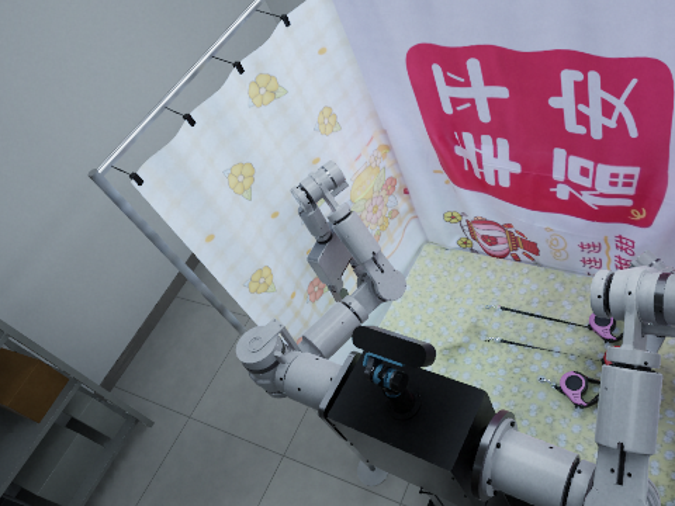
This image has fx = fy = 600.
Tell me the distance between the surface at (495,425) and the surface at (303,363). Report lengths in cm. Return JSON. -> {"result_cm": 47}
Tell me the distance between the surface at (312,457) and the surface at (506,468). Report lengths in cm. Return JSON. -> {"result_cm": 172}
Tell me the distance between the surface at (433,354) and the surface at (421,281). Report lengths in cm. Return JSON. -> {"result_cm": 105}
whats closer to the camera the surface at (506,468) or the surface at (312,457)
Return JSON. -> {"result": "surface at (506,468)"}
